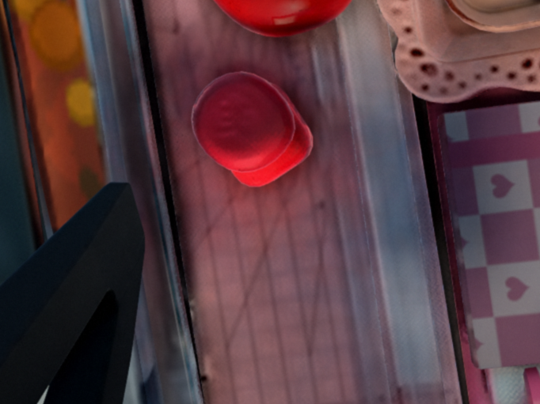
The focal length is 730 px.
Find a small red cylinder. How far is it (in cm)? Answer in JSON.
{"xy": [254, 108], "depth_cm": 24.7}
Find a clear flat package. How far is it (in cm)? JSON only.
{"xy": [175, 381], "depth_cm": 24.4}
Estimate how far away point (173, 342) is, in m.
0.244
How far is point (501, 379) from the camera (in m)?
0.261
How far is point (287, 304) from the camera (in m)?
0.274
